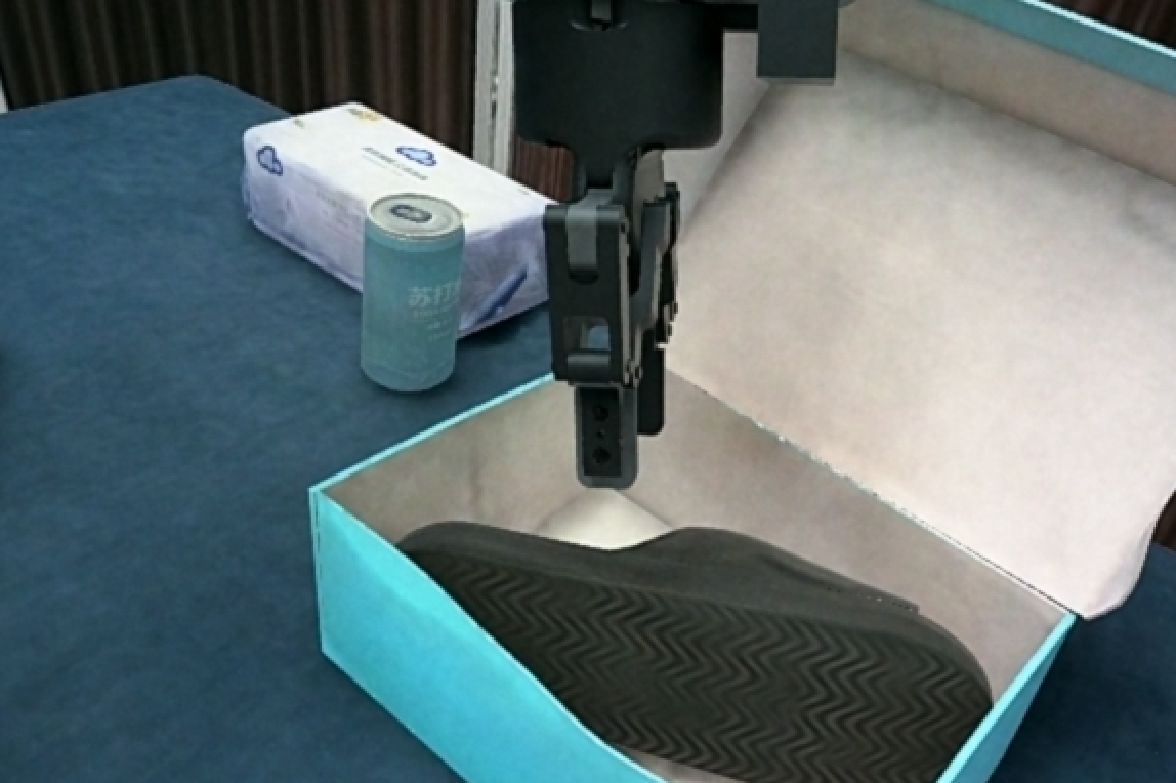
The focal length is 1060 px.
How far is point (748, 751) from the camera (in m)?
0.47
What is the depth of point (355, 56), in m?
1.17
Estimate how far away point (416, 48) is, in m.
1.17
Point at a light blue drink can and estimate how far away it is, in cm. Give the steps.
Position in the image: (416, 353)
Edge pixels: (411, 391), (414, 192)
Size in pixels = √((414 − 411)² + (391 − 192)²) = 199 px
Actual size ≈ 12.2 cm
Distance from the camera = focal length × actual size ÷ size in pixels = 1060 × 12.2 ÷ 199 = 65.0 cm
